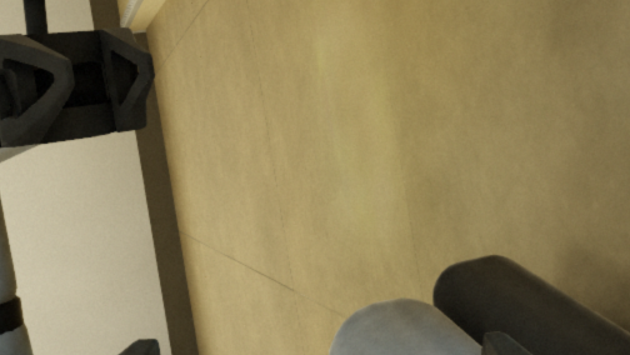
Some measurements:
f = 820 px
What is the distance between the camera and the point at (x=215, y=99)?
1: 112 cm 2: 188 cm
2
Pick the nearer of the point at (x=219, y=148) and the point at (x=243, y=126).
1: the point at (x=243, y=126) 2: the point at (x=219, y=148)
1
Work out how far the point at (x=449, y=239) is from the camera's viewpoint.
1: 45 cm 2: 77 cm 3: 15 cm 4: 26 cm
2
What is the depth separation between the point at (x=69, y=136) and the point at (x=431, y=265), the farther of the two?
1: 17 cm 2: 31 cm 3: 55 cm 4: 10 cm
2
